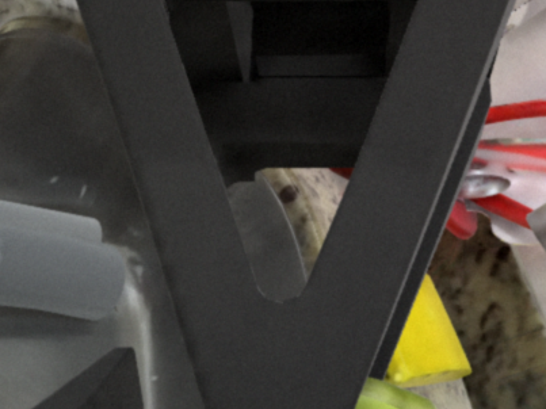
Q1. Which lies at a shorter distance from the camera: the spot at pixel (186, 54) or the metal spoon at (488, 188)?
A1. The spot at pixel (186, 54).

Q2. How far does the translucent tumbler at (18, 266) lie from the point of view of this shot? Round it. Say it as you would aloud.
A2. Fifty-two centimetres.

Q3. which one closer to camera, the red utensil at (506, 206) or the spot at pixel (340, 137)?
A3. The spot at pixel (340, 137).

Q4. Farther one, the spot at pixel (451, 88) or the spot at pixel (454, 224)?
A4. The spot at pixel (454, 224).

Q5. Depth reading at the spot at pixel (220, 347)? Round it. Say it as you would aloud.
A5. Nine centimetres.

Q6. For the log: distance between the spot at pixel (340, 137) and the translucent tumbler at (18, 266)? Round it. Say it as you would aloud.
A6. Forty-two centimetres.

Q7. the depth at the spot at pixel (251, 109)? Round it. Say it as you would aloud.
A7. Fifteen centimetres.

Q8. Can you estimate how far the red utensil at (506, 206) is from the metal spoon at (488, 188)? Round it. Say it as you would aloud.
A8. Two centimetres.

